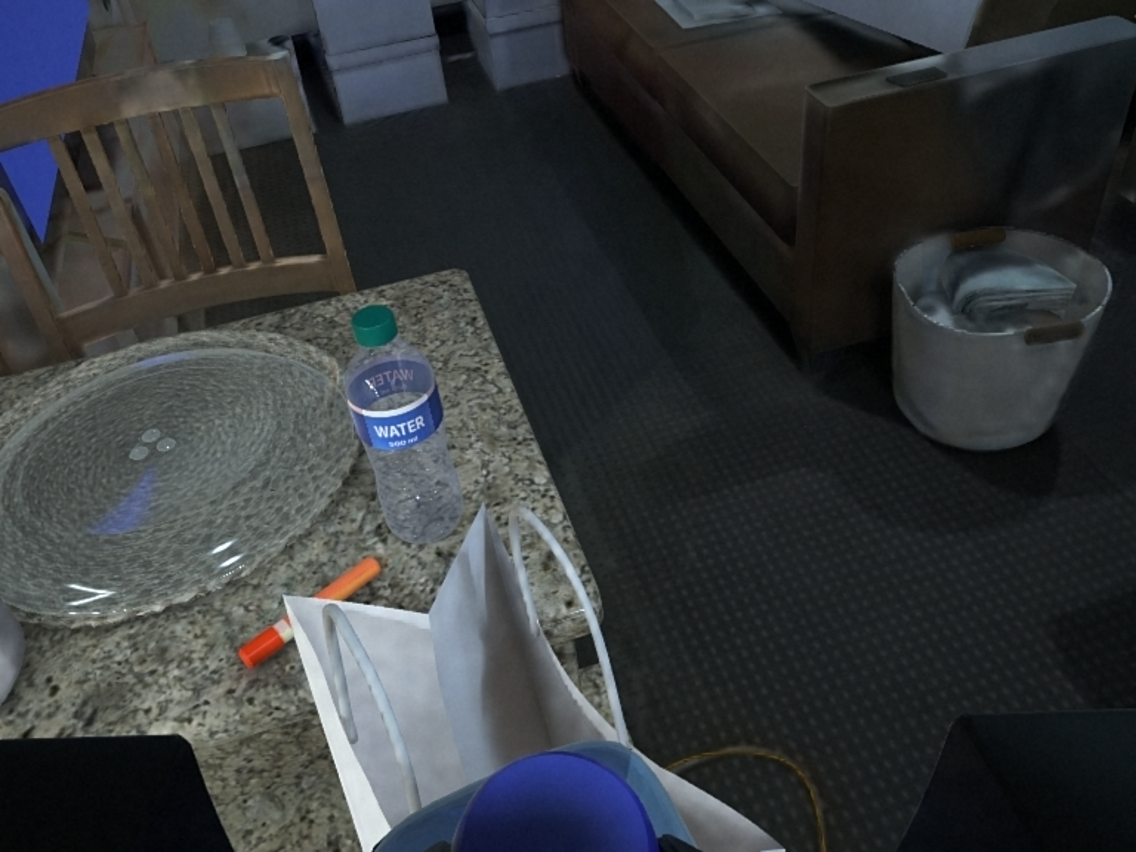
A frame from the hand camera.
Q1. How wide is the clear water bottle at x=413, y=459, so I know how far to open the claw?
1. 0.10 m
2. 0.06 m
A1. 2. 0.06 m

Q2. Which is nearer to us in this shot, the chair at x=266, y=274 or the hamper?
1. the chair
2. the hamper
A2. 1. the chair

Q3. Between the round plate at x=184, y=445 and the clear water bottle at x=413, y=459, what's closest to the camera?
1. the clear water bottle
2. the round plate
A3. 1. the clear water bottle

